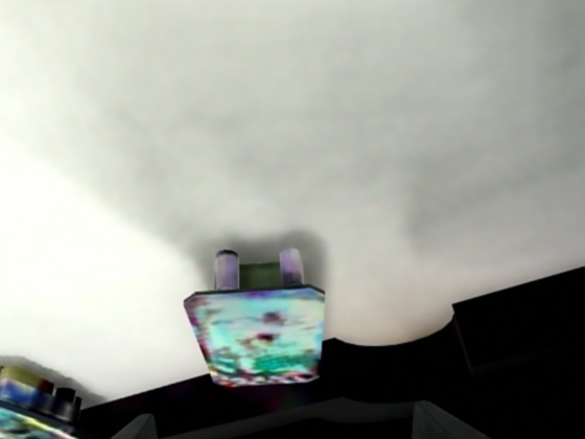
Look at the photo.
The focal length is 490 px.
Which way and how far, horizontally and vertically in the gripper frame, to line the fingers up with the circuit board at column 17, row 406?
left by 10.0 centimeters; down by 4.9 centimeters
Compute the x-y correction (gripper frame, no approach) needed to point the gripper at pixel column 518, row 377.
right by 7.8 centimeters; down by 1.8 centimeters
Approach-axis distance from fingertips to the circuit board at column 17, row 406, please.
6.9 centimeters
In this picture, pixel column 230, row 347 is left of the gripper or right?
left
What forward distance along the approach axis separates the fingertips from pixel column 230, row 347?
4.5 centimeters
